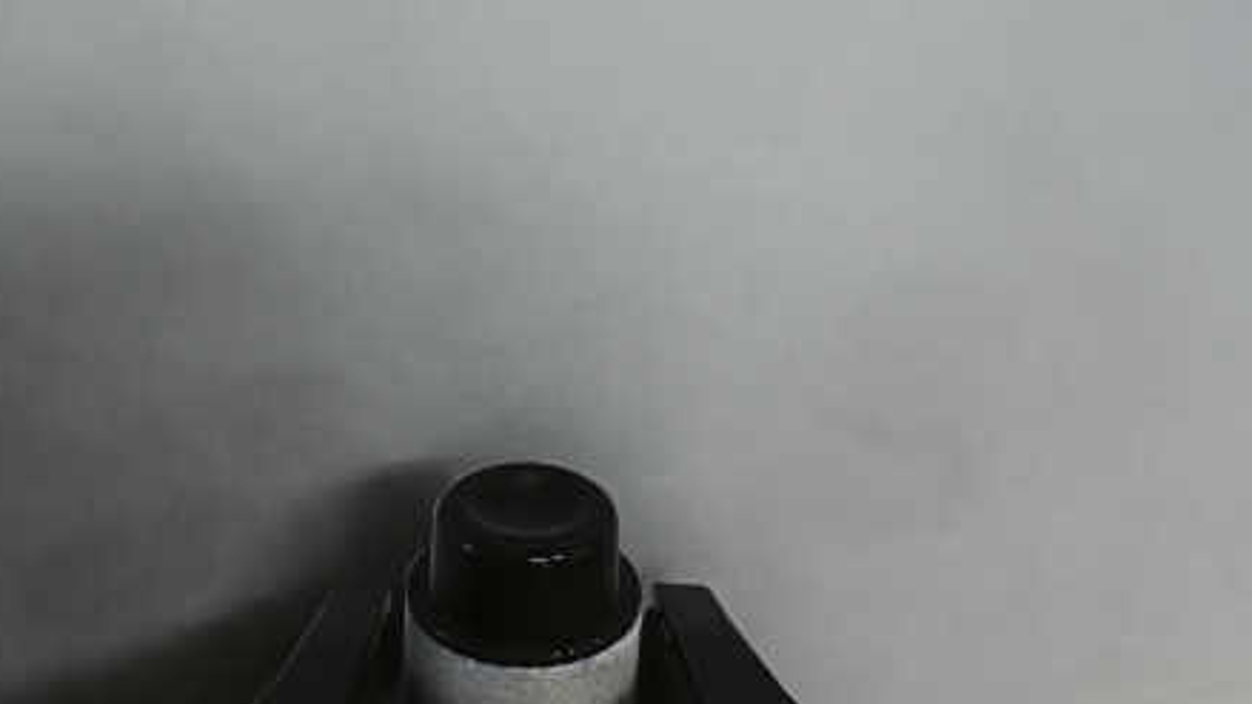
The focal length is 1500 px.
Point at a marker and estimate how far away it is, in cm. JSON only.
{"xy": [546, 679], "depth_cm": 9.6}
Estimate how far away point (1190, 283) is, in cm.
13.1
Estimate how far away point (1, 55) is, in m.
0.103
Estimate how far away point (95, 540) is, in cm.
11.6
